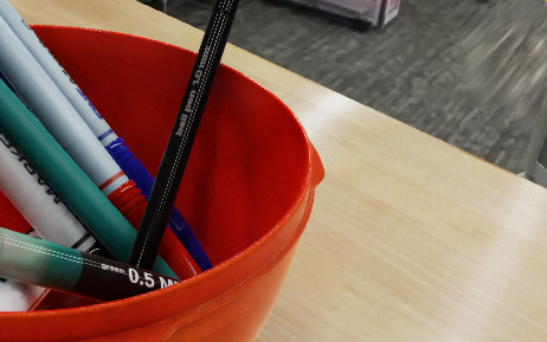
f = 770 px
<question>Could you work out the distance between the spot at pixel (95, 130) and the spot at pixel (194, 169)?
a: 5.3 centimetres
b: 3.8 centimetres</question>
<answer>b</answer>
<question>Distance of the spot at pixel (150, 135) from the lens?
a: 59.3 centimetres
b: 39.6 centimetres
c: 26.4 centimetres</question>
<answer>c</answer>
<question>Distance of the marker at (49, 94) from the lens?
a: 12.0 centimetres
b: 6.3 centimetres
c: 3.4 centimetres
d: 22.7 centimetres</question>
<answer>d</answer>
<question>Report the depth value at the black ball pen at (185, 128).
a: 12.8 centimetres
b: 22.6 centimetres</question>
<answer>b</answer>
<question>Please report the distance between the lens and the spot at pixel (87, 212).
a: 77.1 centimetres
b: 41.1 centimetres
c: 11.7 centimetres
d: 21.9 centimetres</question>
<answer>d</answer>
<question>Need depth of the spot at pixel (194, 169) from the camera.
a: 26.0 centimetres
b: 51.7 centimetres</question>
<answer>a</answer>
